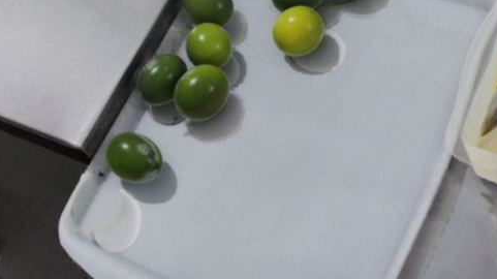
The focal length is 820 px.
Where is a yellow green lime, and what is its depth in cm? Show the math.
Location: (298, 34)
Edges: (272, 31), (323, 31)
Size in pixels = 323 - 272 = 51 px
Actual size: about 5.0 cm
Distance = focal length * actual size / size in pixels = 820 * 5.0 / 51 = 80.4 cm
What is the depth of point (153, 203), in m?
0.805
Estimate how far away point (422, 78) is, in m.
0.796
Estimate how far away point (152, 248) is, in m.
0.783
